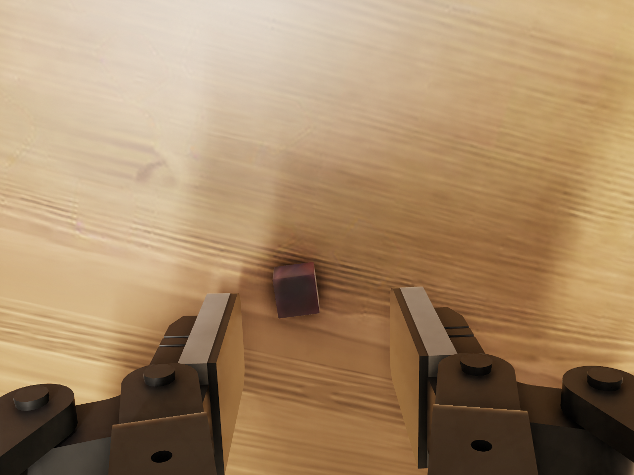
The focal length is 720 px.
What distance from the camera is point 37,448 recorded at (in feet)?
0.331

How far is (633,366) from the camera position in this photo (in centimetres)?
20.3

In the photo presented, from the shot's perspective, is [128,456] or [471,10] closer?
[128,456]

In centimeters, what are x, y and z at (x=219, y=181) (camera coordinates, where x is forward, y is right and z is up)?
(18.6, -2.5, 1.5)

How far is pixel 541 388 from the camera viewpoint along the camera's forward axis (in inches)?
4.64

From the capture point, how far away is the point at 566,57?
7.04 inches

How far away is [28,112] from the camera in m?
0.180

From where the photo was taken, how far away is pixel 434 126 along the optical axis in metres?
0.183

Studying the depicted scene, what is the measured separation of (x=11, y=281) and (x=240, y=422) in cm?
7.4

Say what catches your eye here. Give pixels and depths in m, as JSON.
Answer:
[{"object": "dark cube", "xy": [305, 301], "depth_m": 0.184}]

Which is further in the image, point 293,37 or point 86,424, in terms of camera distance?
point 293,37

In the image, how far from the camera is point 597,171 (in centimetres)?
18.7

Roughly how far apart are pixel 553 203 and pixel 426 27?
57mm

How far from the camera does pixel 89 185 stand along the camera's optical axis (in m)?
0.185

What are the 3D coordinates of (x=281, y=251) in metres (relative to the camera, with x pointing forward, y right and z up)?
(0.191, -0.010, -0.004)

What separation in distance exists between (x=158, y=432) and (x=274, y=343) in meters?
0.109

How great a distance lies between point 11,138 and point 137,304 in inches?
2.11

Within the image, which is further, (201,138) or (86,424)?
(201,138)
